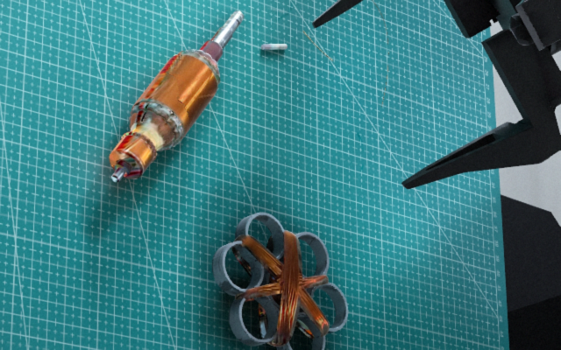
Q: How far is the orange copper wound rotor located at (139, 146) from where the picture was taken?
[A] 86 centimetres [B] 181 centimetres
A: A
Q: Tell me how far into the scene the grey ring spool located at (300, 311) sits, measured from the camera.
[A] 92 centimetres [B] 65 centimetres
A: A
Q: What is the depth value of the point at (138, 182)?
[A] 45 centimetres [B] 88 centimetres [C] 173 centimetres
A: B
